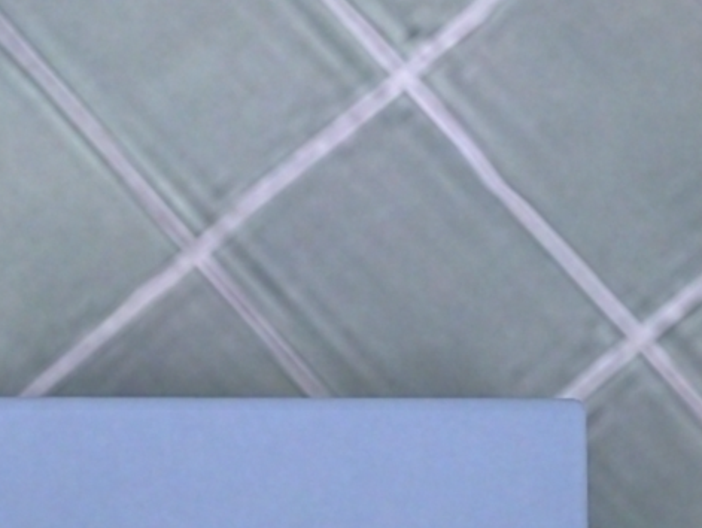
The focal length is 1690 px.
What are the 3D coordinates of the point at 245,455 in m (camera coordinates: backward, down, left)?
(-0.155, 0.018, 0.010)

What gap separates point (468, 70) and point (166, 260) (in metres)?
0.048

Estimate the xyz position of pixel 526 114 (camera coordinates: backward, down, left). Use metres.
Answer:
(-0.230, -0.020, -0.024)

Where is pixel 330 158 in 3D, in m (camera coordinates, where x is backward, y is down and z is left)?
(-0.228, -0.014, 0.003)

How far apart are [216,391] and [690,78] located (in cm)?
7.7

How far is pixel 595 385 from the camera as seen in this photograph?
227 millimetres

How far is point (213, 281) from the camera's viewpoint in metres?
0.224

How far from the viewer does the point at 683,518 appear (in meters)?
0.226

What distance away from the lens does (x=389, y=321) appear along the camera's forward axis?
8.86 inches

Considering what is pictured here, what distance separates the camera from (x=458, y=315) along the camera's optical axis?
22.6 centimetres

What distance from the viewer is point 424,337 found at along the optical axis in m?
0.225

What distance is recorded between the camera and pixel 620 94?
9.07 inches

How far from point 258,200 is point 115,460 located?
0.254 feet

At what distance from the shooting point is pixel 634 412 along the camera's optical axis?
22.7 centimetres

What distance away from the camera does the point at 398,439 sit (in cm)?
15.6

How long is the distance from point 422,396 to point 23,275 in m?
0.056

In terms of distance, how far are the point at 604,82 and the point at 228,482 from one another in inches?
3.91
